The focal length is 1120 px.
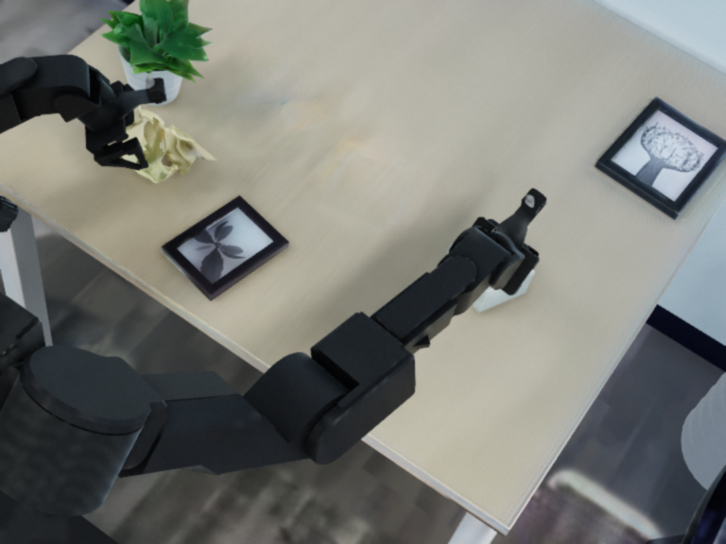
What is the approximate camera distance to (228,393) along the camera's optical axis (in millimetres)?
1144

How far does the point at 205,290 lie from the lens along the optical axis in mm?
1606

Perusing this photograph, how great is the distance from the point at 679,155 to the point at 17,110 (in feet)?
3.53

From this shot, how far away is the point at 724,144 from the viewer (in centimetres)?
191.9

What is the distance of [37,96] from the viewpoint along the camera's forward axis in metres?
1.52

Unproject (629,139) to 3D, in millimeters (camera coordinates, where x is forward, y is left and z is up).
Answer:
(1892, -451, 225)

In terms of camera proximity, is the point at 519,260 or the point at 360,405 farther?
the point at 519,260

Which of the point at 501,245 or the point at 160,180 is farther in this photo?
the point at 160,180

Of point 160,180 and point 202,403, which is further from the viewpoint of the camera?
point 160,180

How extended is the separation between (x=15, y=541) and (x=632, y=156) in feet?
4.03

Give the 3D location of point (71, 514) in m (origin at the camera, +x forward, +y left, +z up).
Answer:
(0.988, 0.258, -0.215)

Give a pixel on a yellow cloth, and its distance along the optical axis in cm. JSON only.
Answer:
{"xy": [157, 133], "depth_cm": 164.7}

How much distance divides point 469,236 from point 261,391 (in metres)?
0.35

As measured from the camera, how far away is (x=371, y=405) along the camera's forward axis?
1298mm

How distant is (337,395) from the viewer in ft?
4.18

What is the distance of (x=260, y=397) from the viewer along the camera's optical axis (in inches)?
50.52

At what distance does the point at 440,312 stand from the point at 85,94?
0.58 metres

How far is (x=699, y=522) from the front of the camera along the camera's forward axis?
1509 millimetres
